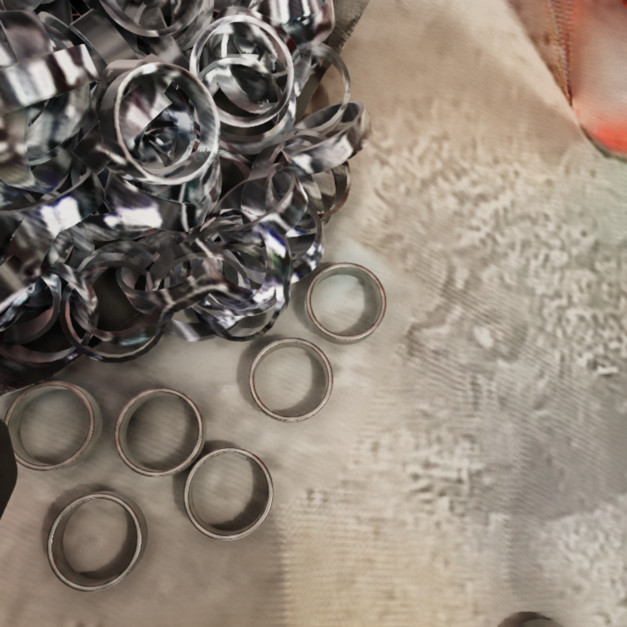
the loose metal ring at pixel (x=32, y=392) depth (centimetres): 24.2
the point at (x=273, y=16) z distance from camera (centimetres): 25.0
the point at (x=63, y=206) depth from viewpoint (centimetres): 21.9
more distant of the silver metal ring at pixel (x=220, y=535) / the point at (x=313, y=114): point at (x=313, y=114)
lens-to-point at (x=143, y=8) distance (centimetres): 24.8
depth at the point at (x=231, y=221) (centimetres): 24.7
the point at (x=54, y=360) z distance from camera (centimetres): 23.7
the point at (x=202, y=429) depth (centimetres): 24.2
